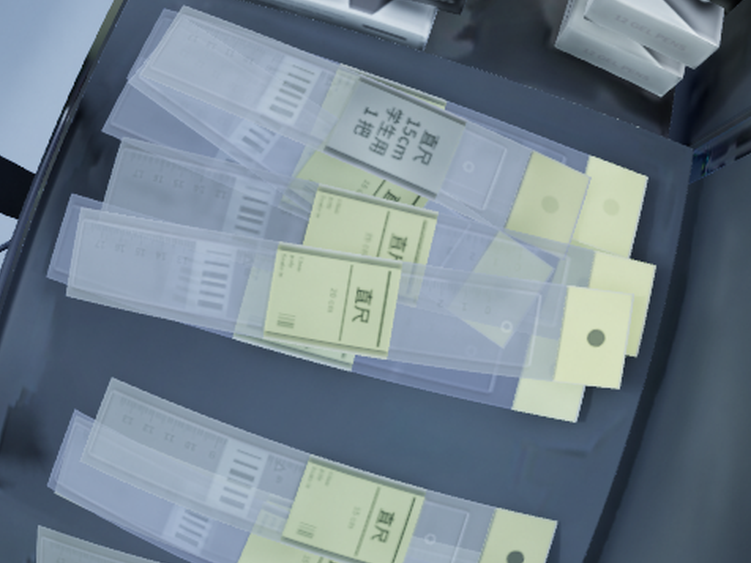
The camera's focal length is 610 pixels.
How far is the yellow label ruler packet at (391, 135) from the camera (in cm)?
28.0
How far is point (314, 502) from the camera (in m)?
0.236
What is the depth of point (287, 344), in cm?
25.2
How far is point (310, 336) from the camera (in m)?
0.249
